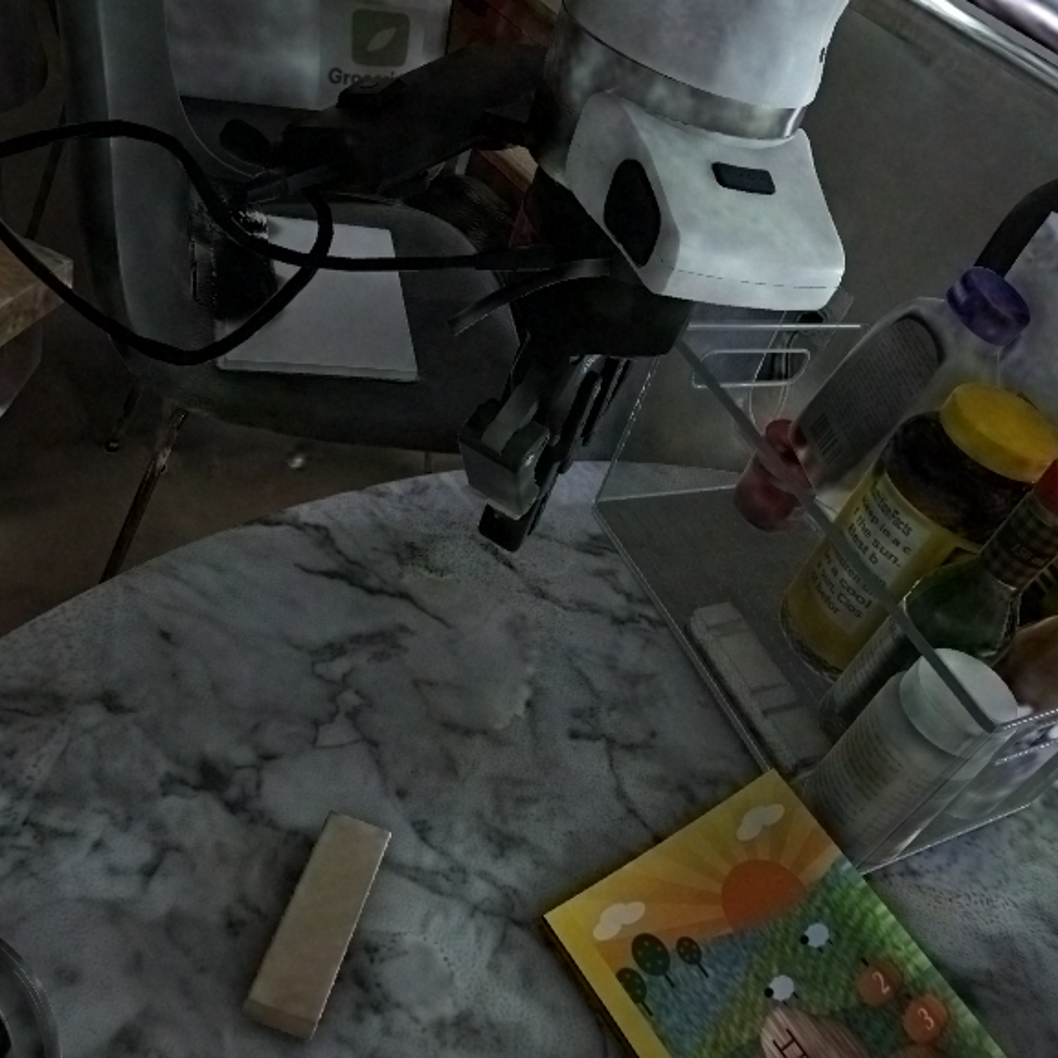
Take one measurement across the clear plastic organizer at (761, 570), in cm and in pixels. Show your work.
True span ~ 27.2 cm
Opposite edges: (646, 380), (1049, 785)
Apparent span = sqrt((1049 - 646)**2 + (785 - 380)**2) = 571 px
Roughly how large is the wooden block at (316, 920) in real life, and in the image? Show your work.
True span ~ 7.6 cm
Opposite edges: (274, 1028), (356, 819)
Apparent span = sqrt((356 - 274)**2 + (1028 - 819)**2) = 225 px
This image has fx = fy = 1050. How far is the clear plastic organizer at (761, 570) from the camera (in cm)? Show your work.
Depth = focal length * true span / apparent span = 1050 * 27.2 / 571 = 50.0 cm
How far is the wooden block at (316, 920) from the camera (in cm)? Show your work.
Depth = focal length * true span / apparent span = 1050 * 7.6 / 225 = 35.5 cm
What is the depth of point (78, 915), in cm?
35.7
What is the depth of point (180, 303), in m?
1.087
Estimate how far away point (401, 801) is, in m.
0.429
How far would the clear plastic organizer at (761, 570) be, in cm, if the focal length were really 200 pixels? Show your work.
Depth = focal length * true span / apparent span = 200 * 27.2 / 571 = 9.5 cm
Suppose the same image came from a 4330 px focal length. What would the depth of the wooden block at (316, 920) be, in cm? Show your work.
Depth = focal length * true span / apparent span = 4330 * 7.6 / 225 = 146.3 cm
